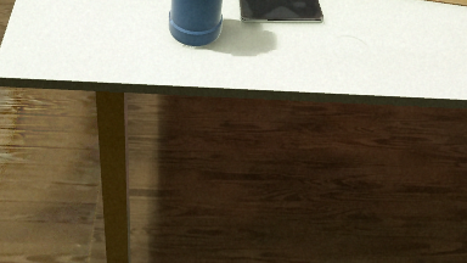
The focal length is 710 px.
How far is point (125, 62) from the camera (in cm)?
120.0
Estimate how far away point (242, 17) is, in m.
1.296
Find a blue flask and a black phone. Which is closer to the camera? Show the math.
Blue flask: pixel (198, 1), depth ≈ 117.4 cm
Black phone: pixel (274, 3), depth ≈ 133.6 cm
Depths: 117.4 < 133.6
Closer: blue flask
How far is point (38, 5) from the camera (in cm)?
128.8
